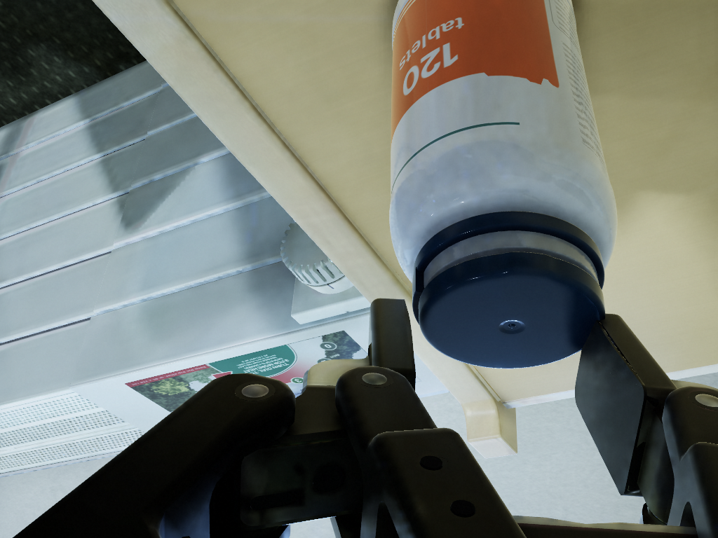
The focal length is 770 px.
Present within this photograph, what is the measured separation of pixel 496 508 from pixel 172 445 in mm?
43

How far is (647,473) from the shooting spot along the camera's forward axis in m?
0.13

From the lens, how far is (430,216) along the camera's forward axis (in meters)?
0.16

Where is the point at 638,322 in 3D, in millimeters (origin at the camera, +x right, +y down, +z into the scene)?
(126, 24, 350)

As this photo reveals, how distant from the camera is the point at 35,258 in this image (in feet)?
2.53

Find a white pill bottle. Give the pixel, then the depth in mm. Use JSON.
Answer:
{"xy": [507, 216], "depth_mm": 154}

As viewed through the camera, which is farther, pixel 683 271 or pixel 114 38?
pixel 114 38

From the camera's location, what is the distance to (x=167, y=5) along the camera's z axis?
0.23 m

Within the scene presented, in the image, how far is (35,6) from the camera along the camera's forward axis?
1.04m

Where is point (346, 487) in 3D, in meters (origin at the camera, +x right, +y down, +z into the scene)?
(-0.002, 0.034, 0.121)

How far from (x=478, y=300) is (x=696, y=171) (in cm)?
15.5

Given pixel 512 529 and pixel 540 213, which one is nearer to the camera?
pixel 512 529

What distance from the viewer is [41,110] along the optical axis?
3.173 ft

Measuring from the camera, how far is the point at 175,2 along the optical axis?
0.23 m

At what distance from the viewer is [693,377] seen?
0.51 metres

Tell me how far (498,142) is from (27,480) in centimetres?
76.6

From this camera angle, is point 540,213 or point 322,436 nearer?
point 322,436
